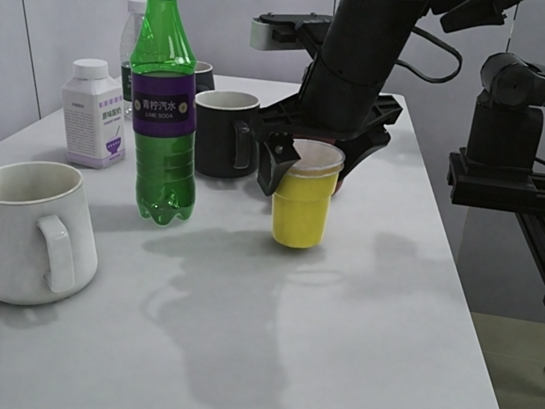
deeper of the surface at 371,23 and the green soda bottle at pixel 168,185:
The green soda bottle at pixel 168,185
the white yogurt bottle at pixel 102,147 observed depth:
70 cm
depth reading for the yellow cup at pixel 290,218:
53 cm
the surface at 448,212 observed depth:
132 cm
